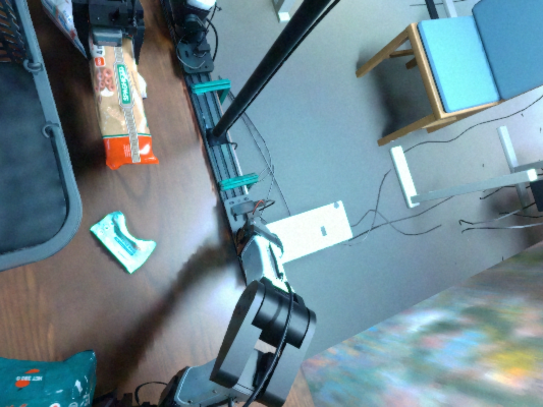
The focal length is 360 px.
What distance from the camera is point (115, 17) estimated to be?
547mm

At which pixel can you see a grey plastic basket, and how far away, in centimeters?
[7,98], 72.0 centimeters

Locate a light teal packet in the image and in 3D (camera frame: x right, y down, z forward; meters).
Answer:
(106, 232), at (-0.336, 0.059, 0.751)

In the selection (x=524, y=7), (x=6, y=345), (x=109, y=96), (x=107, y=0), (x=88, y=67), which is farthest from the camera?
(x=524, y=7)

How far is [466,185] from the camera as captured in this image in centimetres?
157.3

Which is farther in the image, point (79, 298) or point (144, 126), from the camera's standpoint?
point (79, 298)

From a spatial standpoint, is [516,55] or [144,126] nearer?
[144,126]

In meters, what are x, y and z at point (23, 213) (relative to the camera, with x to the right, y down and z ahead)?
(-0.469, 0.018, 0.703)

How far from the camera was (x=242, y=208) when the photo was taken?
2.675 ft

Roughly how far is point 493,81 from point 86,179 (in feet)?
5.518

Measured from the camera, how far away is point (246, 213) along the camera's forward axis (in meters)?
0.820

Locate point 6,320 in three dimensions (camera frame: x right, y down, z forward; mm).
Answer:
(-495, 218, 695)

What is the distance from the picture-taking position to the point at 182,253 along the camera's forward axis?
814 millimetres

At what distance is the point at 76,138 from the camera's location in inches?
30.53

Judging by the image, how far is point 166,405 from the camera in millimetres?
567

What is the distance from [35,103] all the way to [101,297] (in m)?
0.410

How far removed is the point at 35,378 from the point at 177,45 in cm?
68.7

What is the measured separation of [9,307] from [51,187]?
0.237 metres

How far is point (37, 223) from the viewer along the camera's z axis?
0.708m
